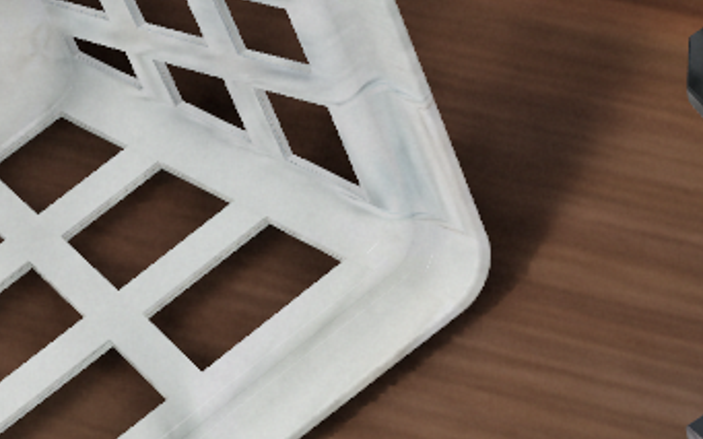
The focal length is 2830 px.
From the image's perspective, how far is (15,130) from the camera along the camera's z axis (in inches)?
15.77

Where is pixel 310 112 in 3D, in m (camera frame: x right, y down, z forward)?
(-0.006, -0.015, 0.402)

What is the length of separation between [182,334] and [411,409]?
3.4 centimetres

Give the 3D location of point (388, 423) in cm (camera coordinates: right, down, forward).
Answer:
(0.5, 2.7, 37.2)

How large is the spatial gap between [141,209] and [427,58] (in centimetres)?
4.7

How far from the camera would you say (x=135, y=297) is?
0.38 m

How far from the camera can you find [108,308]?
38.0cm

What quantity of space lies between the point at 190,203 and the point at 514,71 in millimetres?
50

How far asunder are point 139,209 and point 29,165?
18 mm

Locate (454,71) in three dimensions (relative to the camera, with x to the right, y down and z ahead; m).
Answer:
(0.015, -0.021, 0.403)

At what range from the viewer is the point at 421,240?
0.38 metres

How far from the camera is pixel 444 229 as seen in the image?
0.38 metres

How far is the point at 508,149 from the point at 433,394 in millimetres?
40

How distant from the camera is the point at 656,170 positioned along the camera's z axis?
39.0 cm

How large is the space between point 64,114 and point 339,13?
0.201 feet

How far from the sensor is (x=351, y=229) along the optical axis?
381 mm

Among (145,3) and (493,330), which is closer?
(493,330)

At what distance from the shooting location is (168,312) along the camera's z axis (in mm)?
386

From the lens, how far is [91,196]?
392 mm
